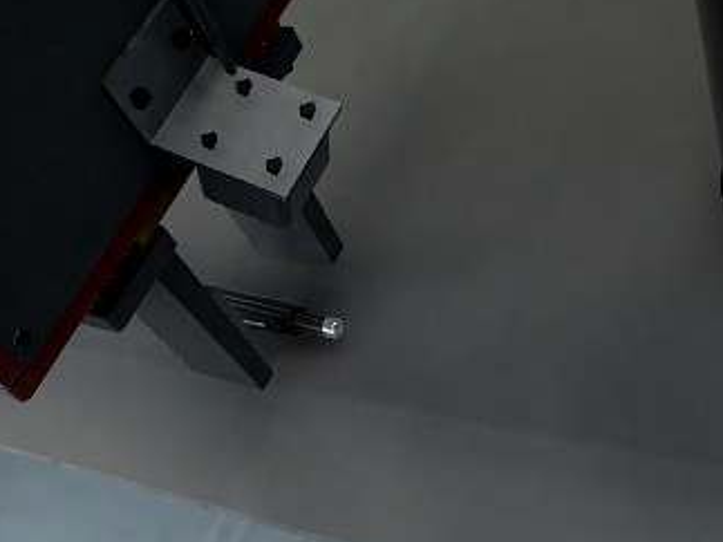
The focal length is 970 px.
What's the range from the camera to the point at (119, 231)? Write numbers in words.
two hundred eleven millimetres
How much distance separates the camera from the point at (16, 267)? Write numbers in words.
one hundred ninety millimetres
What distance separates the point at (119, 231) from the point at (88, 180)? Write numbers in words.
fifteen millimetres
What depth does the camera see the point at (88, 180) at? Write numbers in words.
two hundred two millimetres
Compute the depth of the point at (144, 157) in camera coordinates. Write numbers in words.
two hundred fifteen millimetres
